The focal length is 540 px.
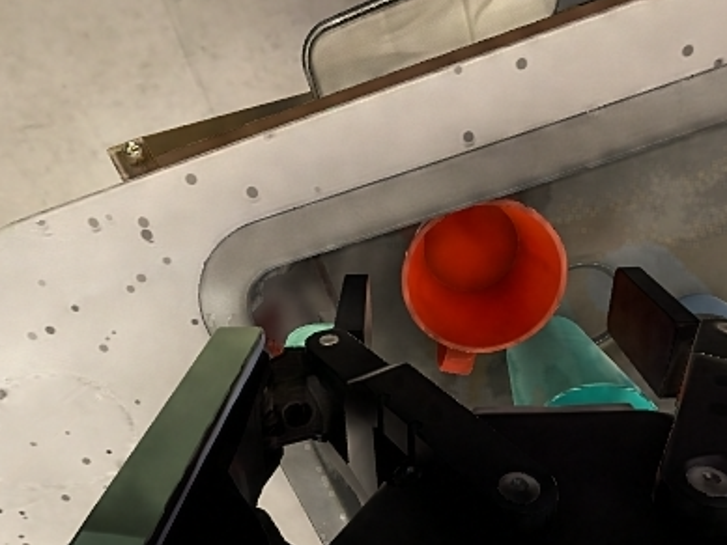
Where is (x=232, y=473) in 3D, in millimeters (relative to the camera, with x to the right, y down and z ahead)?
(-21, 33, 88)

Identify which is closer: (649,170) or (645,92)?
(645,92)

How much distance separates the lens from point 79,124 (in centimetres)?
71.5

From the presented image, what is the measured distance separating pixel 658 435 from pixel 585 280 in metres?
0.16

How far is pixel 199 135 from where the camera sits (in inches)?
7.97

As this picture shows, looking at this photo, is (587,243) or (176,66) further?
(176,66)

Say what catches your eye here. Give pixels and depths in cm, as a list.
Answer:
- red-orange cup (505,251): 22.2 cm

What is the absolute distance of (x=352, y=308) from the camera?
5.29 inches

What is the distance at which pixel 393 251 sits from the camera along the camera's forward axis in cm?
22.8

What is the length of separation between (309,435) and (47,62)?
73.6 cm

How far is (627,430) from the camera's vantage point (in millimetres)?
84

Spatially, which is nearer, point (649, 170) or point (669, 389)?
point (669, 389)

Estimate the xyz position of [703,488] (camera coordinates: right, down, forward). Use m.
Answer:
(0.044, 0.028, 0.065)

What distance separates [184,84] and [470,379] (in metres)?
0.59

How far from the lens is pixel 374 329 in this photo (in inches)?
9.51

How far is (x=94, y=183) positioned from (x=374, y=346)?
0.63 meters

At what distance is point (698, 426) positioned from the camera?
76 millimetres

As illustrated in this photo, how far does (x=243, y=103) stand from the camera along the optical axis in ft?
2.27
